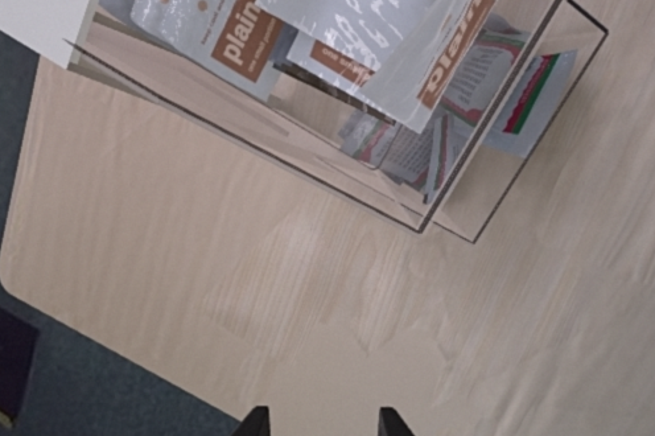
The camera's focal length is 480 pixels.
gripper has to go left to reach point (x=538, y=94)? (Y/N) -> N
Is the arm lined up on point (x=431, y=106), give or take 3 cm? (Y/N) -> N
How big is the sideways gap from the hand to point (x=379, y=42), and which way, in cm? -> right: 2.0
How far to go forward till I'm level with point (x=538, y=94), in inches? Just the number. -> 8.6
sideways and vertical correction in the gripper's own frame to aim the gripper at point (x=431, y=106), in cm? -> right: 4.1, up: 5.0
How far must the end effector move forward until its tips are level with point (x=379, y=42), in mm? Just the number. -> 126
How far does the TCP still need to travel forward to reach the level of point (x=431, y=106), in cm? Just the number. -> 12.0
